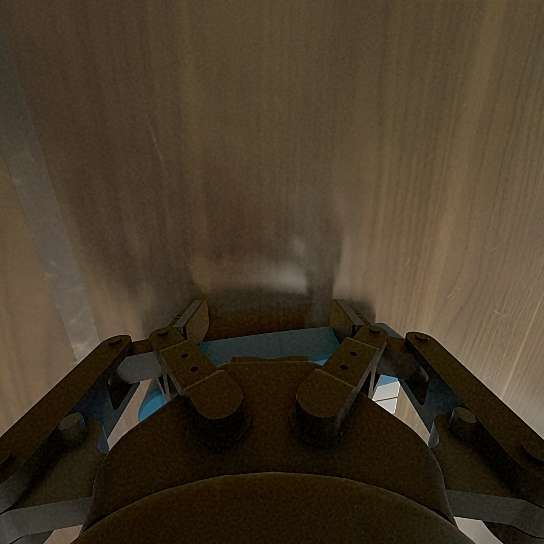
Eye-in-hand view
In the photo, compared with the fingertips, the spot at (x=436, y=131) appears higher.
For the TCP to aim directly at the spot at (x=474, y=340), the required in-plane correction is 18.4 cm right and 4.4 cm down.
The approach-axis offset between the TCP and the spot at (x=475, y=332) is 2.3 cm.
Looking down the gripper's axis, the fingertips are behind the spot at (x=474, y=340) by 2.3 cm.
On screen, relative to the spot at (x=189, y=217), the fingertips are lower.
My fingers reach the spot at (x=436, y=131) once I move 10.6 cm right, 11.6 cm up and 1.3 cm forward.
